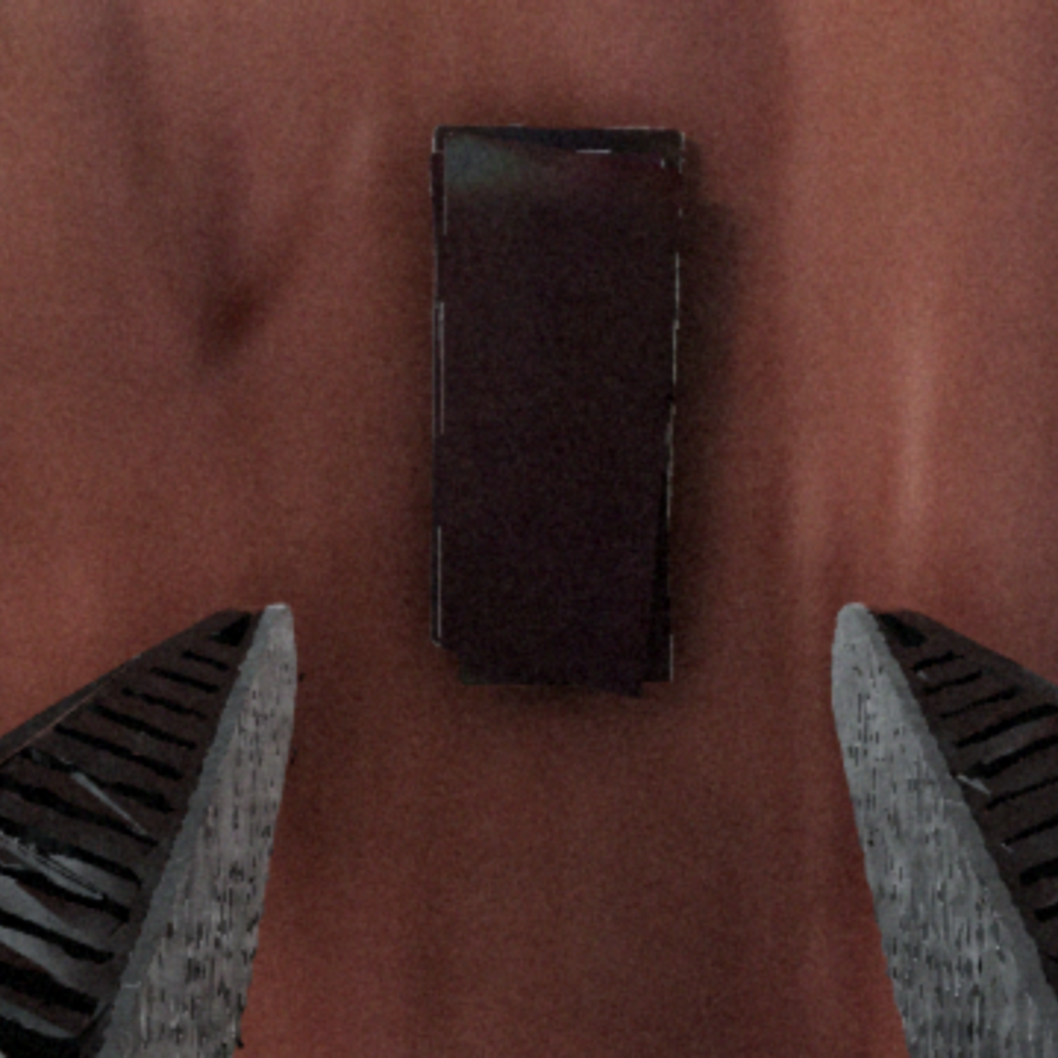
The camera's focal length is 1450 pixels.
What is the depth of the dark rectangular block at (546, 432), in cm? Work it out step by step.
Actual span ≈ 5.4 cm
Opposite edges: (531, 672), (564, 150)
Span in pixels = √((564 - 531)² + (672 - 150)²) = 523 px
Depth = focal length · actual span / span in pixels = 1450 · 5.4 / 523 = 15.0 cm
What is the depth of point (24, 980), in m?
0.085
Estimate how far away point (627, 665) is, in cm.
15.4
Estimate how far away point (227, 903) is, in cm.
10.3
